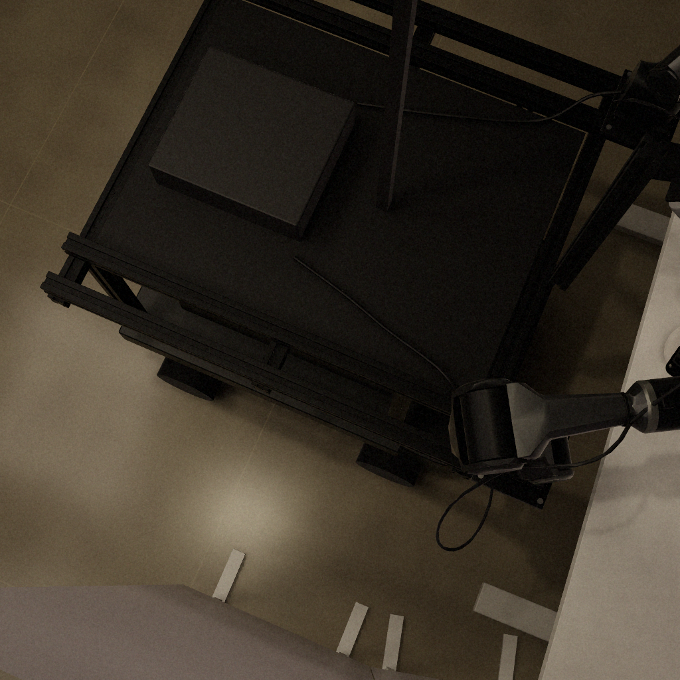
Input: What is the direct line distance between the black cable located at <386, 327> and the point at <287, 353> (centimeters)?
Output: 16 centimetres
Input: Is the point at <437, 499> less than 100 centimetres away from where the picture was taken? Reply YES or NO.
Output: NO
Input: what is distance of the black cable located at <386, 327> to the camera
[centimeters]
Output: 151 centimetres
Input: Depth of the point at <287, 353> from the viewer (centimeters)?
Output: 153 centimetres
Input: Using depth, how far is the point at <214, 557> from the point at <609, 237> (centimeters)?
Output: 121 centimetres
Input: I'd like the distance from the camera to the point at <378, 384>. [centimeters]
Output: 149 centimetres
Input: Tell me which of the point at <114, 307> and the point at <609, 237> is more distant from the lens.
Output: the point at <609, 237>
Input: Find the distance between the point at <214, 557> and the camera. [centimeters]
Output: 215 centimetres
